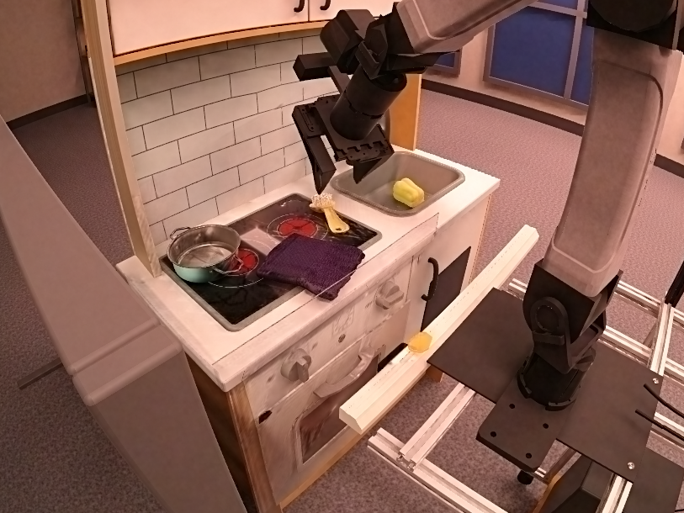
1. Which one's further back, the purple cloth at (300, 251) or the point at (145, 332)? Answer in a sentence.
Comparing the point at (145, 332) and the purple cloth at (300, 251), the more distant object is the purple cloth at (300, 251).
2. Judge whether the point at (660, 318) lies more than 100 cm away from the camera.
no
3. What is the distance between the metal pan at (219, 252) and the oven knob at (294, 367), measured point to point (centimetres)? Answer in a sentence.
The real-world distance between the metal pan at (219, 252) and the oven knob at (294, 367) is approximately 20.0 cm.
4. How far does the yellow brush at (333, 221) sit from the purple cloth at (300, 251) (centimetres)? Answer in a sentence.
A string stretched from the purple cloth at (300, 251) to the yellow brush at (333, 221) would measure 10.3 cm.
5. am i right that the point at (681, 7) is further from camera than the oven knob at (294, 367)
no
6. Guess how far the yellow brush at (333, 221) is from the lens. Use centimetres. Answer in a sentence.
The z-distance from the camera to the yellow brush at (333, 221) is 64.9 cm.
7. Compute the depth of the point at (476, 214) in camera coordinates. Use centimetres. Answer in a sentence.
In camera coordinates, the point at (476, 214) has a depth of 80.7 cm.
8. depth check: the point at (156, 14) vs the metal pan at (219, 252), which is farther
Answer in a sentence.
Of the point at (156, 14) and the metal pan at (219, 252), the one farther from the camera is the metal pan at (219, 252).
